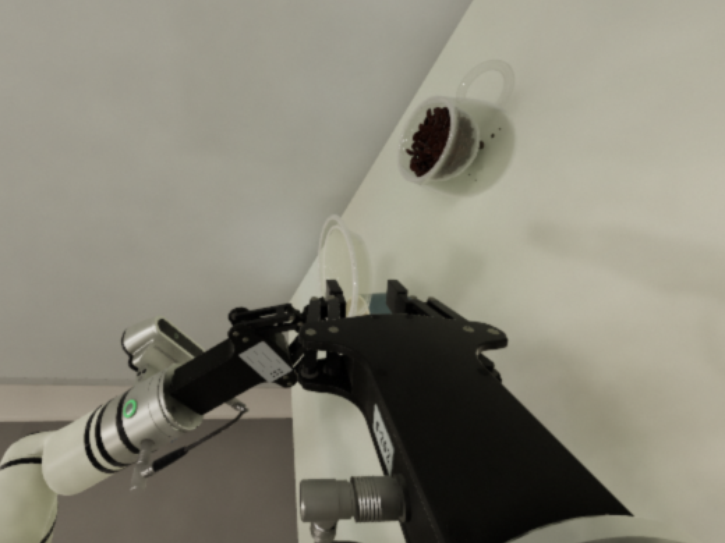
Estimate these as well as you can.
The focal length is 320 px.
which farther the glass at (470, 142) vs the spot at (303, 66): spot at (303, 66)
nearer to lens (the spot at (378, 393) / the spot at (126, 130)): spot at (378, 393)
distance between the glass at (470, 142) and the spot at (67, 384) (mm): 2025
